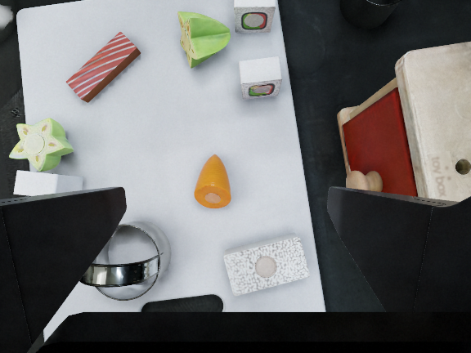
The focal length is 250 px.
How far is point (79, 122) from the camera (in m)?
0.260
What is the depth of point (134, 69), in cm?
26.2
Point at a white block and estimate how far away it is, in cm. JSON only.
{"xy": [280, 252], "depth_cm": 22.6}
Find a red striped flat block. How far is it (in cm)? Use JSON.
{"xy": [114, 64], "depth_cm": 25.0}
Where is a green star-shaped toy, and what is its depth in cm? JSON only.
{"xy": [35, 148], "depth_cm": 22.7}
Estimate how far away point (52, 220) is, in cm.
7.0
